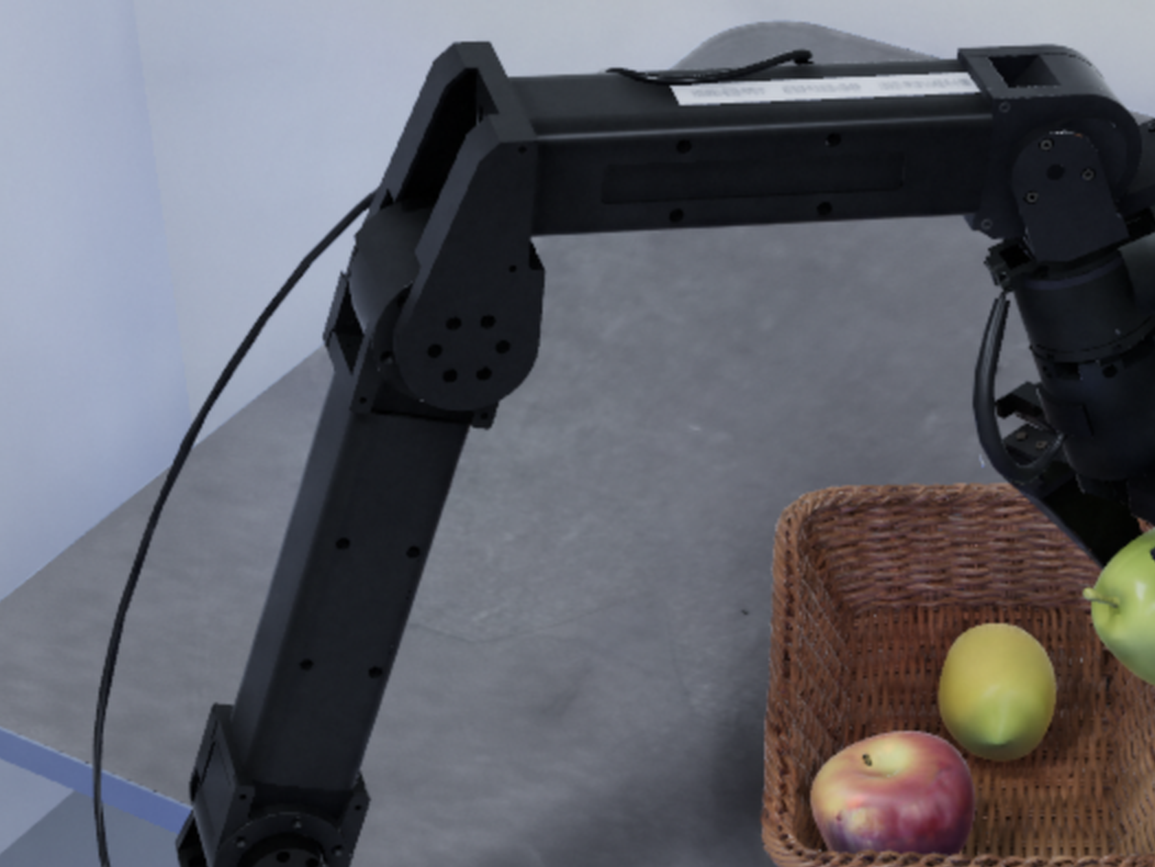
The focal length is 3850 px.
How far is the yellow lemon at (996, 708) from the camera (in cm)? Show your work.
True size ≈ 6.7 cm
Edges: (996, 623), (996, 761)
Size in pixels = 761 − 623 = 138 px
Depth = focal length × true size ÷ size in pixels = 3850 × 6.7 ÷ 138 = 186.9 cm
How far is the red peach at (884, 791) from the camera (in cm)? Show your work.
True size ≈ 7.4 cm
Edges: (810, 790), (974, 794)
Size in pixels = √((974 − 810)² + (794 − 790)²) = 164 px
Depth = focal length × true size ÷ size in pixels = 3850 × 7.4 ÷ 164 = 173.7 cm
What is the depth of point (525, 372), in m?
1.498
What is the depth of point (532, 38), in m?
2.571
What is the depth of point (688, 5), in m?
2.470
